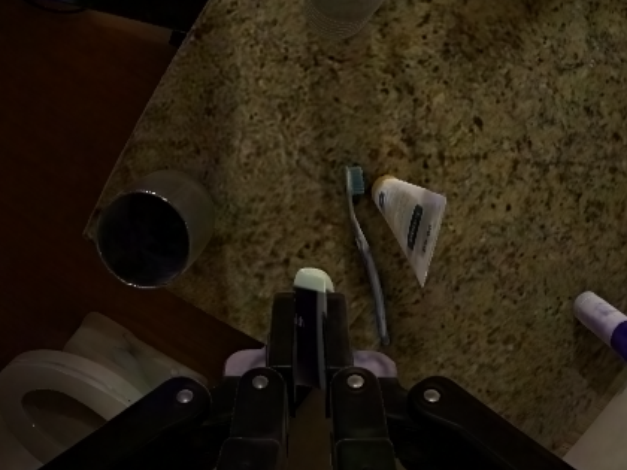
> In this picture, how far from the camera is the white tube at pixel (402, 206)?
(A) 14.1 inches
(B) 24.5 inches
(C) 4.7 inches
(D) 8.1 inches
A
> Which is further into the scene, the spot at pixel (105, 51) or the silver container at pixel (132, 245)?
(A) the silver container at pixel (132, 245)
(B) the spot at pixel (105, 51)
B
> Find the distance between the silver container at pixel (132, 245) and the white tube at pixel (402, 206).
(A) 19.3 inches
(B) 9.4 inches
B
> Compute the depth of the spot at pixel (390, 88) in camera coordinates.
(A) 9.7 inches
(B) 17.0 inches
B
